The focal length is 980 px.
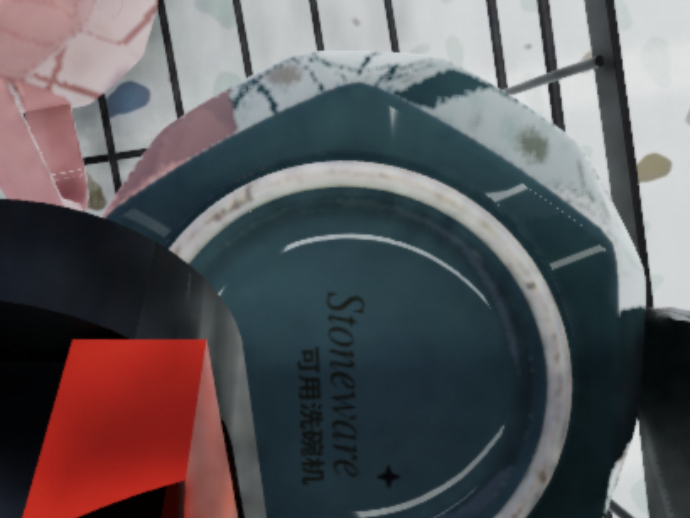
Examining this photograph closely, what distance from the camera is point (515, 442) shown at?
10.4cm

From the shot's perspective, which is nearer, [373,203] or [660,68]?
[373,203]

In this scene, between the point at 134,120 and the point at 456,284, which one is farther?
the point at 134,120

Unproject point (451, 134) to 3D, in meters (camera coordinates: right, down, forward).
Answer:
(0.011, -0.013, 0.103)

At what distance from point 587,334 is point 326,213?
0.030 metres

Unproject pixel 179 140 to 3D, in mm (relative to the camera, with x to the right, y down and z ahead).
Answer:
(-20, -14, 117)

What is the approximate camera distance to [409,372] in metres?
0.106

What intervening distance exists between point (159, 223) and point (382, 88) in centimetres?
2.8

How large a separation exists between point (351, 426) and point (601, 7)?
0.143 meters

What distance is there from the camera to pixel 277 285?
106mm

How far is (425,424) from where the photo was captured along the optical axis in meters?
0.106

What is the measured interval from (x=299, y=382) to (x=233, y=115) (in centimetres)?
3.2

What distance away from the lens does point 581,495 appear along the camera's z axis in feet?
0.342

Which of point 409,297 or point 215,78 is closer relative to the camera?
point 409,297

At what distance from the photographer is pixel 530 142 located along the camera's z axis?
0.114 metres

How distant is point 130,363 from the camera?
1.9 centimetres

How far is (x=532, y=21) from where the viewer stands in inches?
14.49
